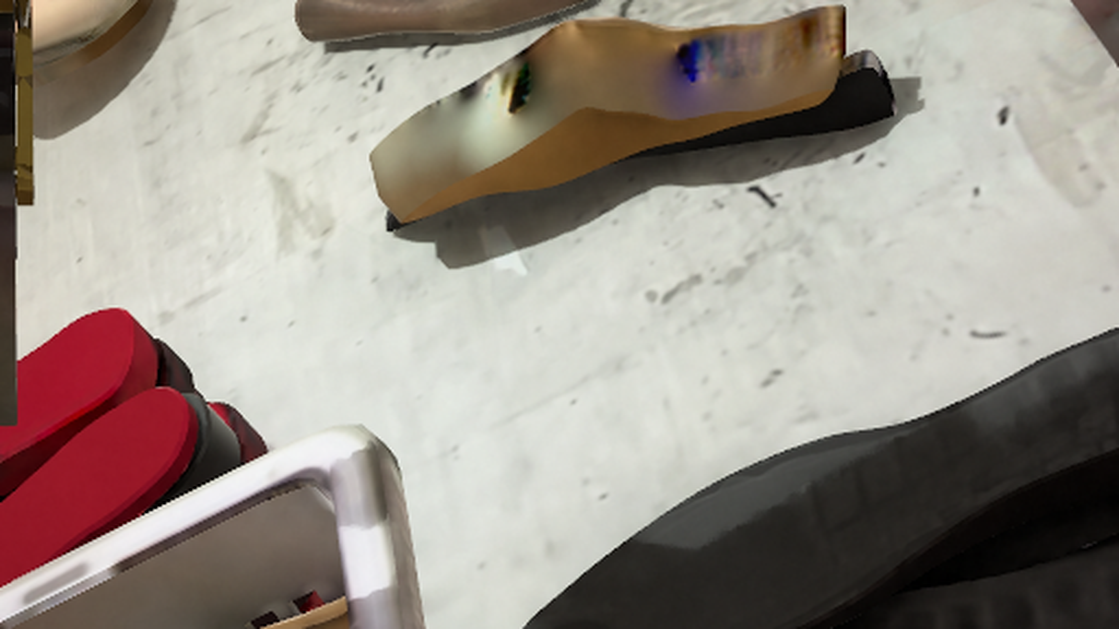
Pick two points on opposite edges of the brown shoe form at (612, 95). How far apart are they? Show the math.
Real size ≈ 19.4 cm
Edges: (374, 149), (845, 44)
Apparent size = sqrt((845 - 374)^2 + (149 - 44)^2) = 483 px
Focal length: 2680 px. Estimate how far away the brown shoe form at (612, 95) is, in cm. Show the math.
Distance = focal length * real size / apparent size = 2680 * 19.4 / 483 = 107.6 cm
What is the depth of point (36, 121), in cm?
129.6
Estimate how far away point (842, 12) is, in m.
0.99
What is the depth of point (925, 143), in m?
0.99
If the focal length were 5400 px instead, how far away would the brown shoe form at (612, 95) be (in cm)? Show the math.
Distance = focal length * real size / apparent size = 5400 * 19.4 / 483 = 216.9 cm
